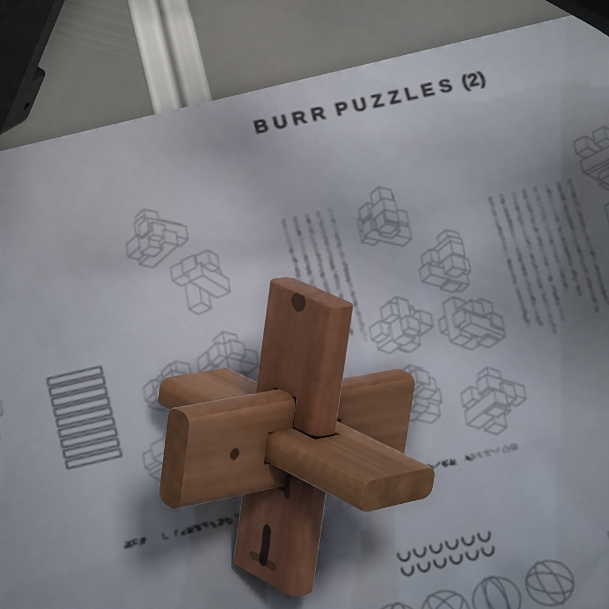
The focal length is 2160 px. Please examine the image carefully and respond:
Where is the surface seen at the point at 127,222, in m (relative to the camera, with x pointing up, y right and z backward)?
(0.026, -0.055, -0.676)

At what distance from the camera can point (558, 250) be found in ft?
2.226

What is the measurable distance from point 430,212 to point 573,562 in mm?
119

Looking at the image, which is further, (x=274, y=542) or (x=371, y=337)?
(x=371, y=337)

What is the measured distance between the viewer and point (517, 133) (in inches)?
27.19

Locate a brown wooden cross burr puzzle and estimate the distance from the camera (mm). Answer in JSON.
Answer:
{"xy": [305, 325], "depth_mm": 605}

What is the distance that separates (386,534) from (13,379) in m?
0.123

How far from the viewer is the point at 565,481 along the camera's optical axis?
0.655 meters

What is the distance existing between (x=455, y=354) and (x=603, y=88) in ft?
0.339

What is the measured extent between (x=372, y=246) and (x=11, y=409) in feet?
0.403

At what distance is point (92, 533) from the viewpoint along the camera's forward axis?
2.114 feet

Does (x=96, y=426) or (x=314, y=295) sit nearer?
(x=314, y=295)

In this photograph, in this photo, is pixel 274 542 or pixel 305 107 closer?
pixel 274 542

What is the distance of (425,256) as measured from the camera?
676mm

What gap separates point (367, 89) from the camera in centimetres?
69.3

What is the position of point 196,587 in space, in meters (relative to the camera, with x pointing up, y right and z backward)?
(-0.084, -0.032, -0.640)

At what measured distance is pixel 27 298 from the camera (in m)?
0.667

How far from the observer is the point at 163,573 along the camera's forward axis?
0.641 m
